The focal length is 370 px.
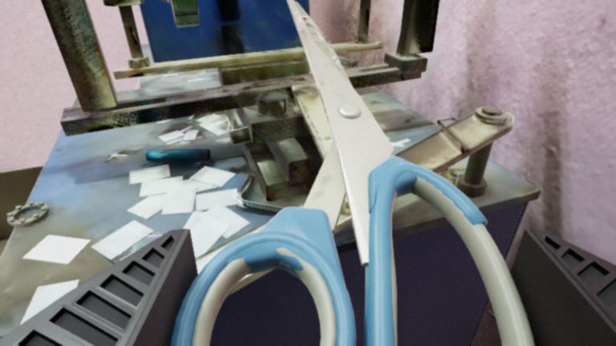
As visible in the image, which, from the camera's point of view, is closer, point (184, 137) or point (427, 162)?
point (427, 162)

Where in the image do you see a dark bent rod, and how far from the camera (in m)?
(249, 181), 0.247 m

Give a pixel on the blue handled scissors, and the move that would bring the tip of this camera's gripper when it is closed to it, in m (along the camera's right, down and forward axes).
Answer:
(307,242), offset (-0.012, -0.003, -0.011)

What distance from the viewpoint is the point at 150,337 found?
6.4 centimetres

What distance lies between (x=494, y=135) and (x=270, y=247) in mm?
170

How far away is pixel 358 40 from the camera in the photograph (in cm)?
37.1

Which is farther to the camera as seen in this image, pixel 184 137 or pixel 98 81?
pixel 184 137

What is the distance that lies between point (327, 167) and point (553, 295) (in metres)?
0.06

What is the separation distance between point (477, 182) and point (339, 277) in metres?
0.18

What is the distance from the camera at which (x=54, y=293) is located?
0.17m

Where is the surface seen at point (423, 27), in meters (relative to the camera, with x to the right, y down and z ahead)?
(0.088, -0.111, 0.278)

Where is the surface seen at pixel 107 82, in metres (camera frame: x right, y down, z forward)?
(-0.125, -0.057, 0.228)

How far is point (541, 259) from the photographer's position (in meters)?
0.08

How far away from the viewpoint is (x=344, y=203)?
0.544 feet

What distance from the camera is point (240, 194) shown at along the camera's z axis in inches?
9.14

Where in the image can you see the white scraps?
(216, 130)

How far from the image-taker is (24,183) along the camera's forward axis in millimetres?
375

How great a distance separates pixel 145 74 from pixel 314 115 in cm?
16.9

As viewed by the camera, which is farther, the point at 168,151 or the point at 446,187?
the point at 168,151

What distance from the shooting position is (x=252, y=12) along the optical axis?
1.588 ft
